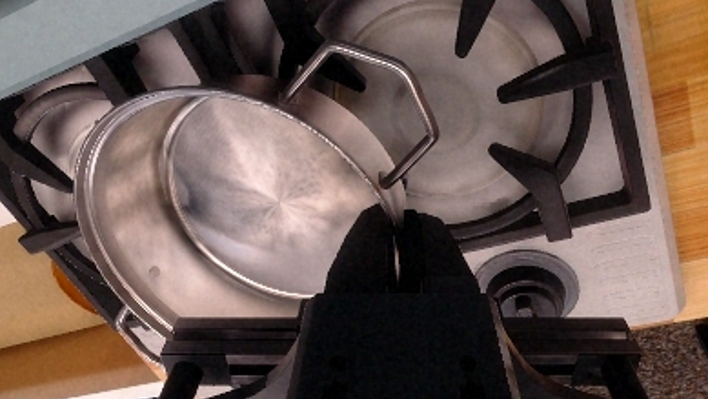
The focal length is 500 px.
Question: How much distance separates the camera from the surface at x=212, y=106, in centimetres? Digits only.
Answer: 15.3

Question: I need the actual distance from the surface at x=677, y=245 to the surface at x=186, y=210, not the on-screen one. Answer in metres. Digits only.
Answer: 0.209

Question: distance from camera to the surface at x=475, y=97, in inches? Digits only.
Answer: 7.0

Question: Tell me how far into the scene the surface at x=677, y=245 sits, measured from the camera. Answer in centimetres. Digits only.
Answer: 21.6

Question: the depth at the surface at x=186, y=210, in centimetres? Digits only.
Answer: 17.9

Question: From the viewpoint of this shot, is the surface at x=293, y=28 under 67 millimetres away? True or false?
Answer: false

